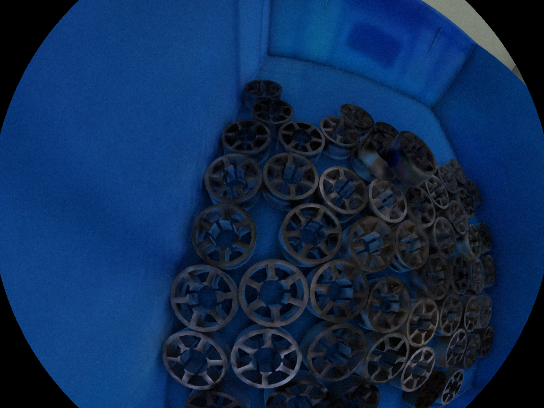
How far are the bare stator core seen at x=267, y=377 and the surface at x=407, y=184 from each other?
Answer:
140 mm
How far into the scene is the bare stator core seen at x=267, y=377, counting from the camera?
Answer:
70 mm
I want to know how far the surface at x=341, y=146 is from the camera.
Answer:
137 mm
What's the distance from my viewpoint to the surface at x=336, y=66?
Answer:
232 mm
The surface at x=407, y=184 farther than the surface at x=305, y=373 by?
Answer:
27 mm
